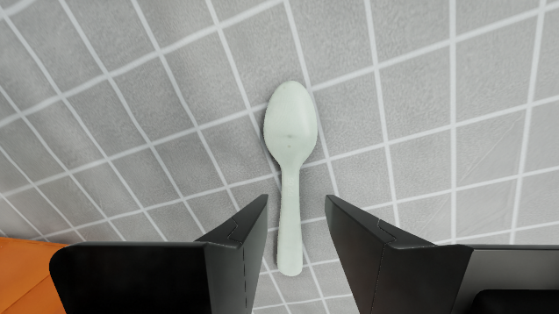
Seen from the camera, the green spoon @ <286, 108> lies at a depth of eleven centimetres.
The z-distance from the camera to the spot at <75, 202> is sixteen centimetres.
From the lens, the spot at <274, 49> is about eleven centimetres away.
